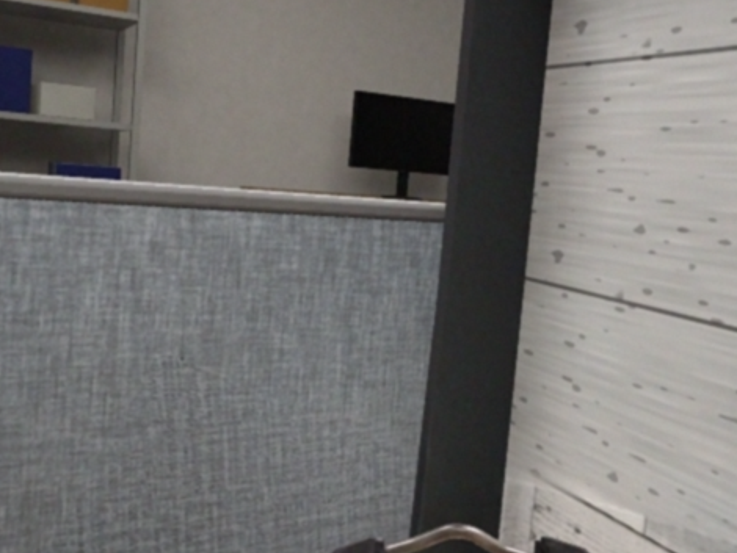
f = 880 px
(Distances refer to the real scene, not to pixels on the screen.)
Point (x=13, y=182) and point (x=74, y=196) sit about 1.0 inches from each other.
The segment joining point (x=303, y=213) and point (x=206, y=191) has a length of 2.1 inches.
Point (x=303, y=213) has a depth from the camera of 17.9 inches.
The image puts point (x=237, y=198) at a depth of 17.2 inches.
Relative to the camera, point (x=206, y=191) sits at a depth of 16.9 inches.
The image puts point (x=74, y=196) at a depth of 15.8 inches.
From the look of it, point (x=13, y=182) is 15.4 inches from the camera.
